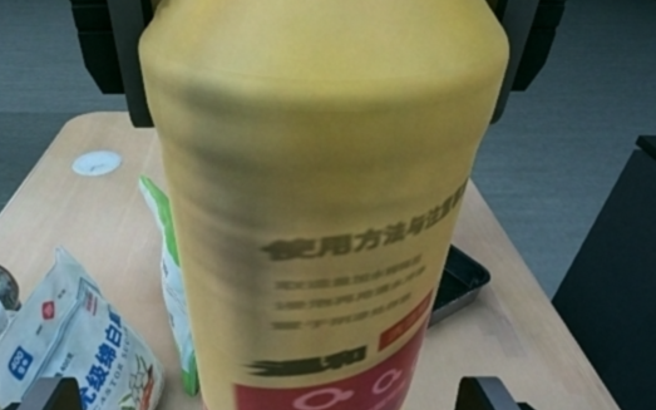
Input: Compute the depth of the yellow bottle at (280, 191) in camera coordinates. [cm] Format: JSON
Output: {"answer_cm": 7}
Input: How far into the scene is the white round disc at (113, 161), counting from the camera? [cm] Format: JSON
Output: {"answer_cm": 74}
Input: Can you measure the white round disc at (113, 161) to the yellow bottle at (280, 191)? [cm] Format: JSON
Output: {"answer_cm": 76}
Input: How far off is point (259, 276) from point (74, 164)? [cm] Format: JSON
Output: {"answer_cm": 76}
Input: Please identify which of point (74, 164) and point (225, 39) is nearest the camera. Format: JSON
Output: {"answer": "point (225, 39)"}
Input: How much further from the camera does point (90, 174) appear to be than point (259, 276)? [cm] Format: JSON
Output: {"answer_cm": 62}
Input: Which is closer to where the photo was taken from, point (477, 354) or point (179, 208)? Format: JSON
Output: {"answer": "point (179, 208)"}
